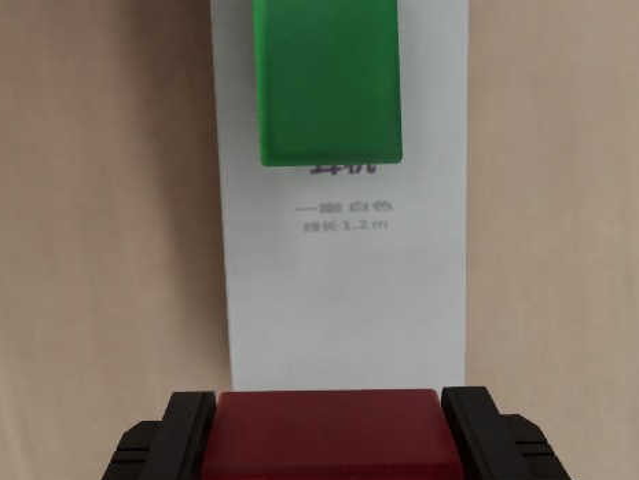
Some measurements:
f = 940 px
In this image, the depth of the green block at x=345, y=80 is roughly 18 centimeters.
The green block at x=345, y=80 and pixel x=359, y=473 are 8 centimeters apart.
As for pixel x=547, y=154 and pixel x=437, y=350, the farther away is pixel x=547, y=154.
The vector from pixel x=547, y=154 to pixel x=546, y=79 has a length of 3 centimeters.
